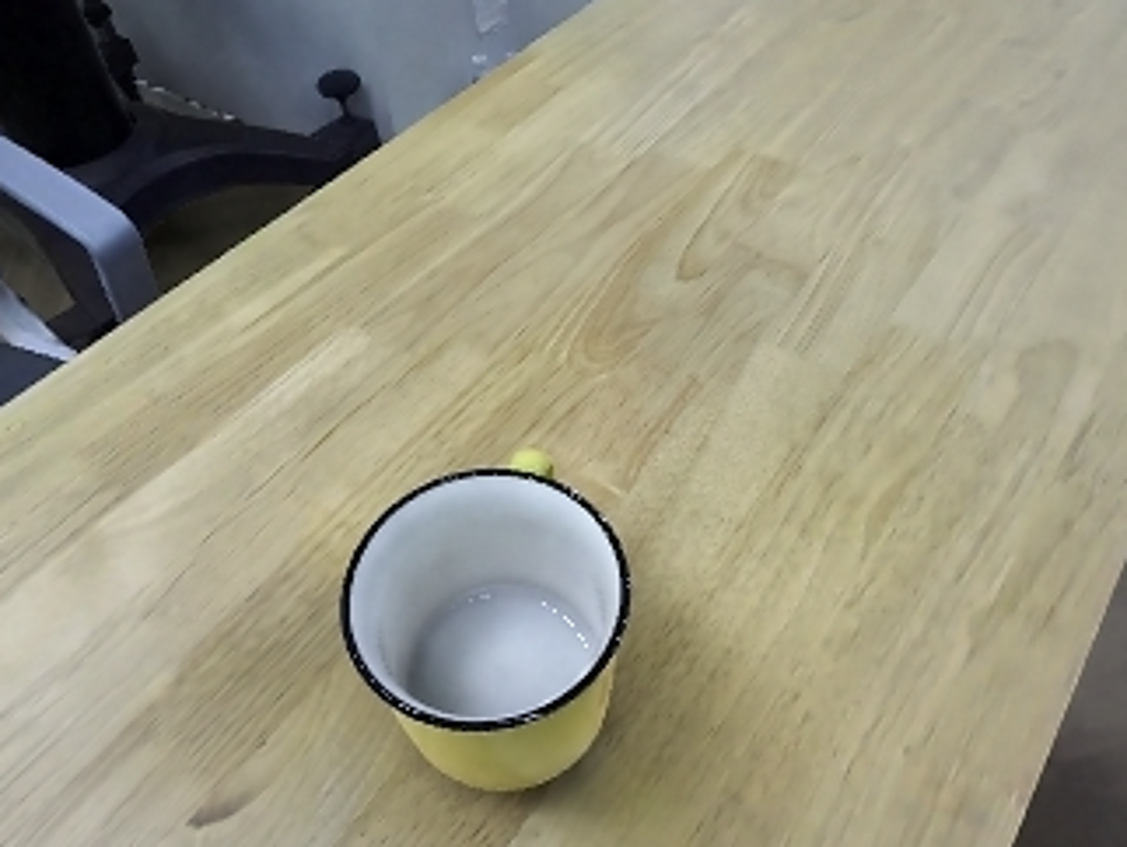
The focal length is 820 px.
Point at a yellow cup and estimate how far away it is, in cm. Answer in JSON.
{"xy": [526, 568], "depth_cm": 33.8}
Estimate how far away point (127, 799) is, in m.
0.322
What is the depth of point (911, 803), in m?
0.295
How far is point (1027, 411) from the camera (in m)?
0.402
